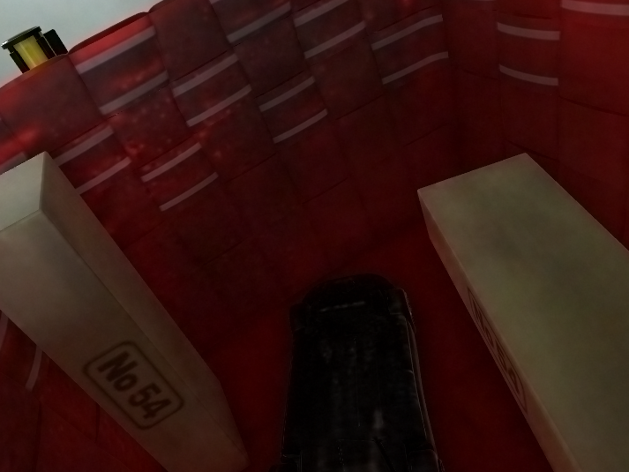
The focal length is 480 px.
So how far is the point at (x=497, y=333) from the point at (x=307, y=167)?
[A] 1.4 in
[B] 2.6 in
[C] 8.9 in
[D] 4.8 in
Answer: B
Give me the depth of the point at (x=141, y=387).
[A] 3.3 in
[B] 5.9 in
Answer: A
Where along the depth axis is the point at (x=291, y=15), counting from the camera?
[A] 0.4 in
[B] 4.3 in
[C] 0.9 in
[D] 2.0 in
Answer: B
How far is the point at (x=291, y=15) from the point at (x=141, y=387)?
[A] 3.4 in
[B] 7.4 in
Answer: A
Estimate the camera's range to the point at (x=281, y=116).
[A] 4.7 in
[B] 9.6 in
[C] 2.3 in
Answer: A
